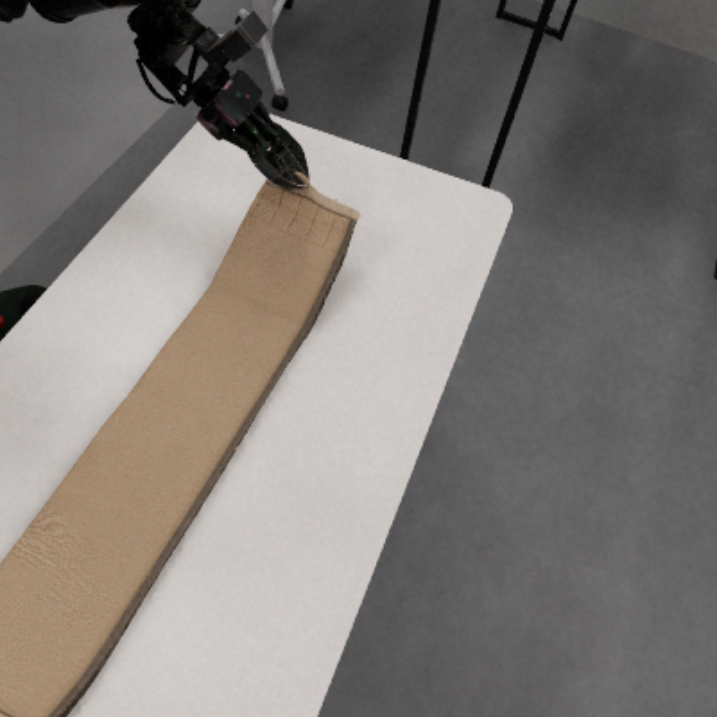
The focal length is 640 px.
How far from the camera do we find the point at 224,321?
3.102 feet

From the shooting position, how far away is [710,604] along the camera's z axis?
5.269 feet

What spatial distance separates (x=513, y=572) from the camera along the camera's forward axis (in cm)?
159.9

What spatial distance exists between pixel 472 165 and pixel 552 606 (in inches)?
63.14

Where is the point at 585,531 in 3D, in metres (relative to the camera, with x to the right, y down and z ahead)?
(0.598, 0.456, 1.680)

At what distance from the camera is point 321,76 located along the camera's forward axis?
265.5cm

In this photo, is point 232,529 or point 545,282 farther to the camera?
point 545,282

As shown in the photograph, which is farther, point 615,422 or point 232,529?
point 615,422

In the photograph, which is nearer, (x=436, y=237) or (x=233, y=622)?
(x=233, y=622)

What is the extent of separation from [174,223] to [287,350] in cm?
31.6

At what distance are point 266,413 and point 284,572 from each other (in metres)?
0.22

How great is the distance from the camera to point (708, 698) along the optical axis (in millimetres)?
1482

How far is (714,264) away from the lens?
229.4 centimetres

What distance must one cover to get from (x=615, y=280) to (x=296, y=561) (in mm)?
1787

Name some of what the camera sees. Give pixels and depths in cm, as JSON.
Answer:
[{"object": "long tan slab", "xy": [262, 300], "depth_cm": 97.1}]

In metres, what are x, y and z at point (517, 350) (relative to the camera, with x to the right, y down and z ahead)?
(0.491, -0.024, 1.987)

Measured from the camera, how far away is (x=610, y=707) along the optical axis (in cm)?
144.9

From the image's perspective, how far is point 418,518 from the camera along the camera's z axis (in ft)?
5.42
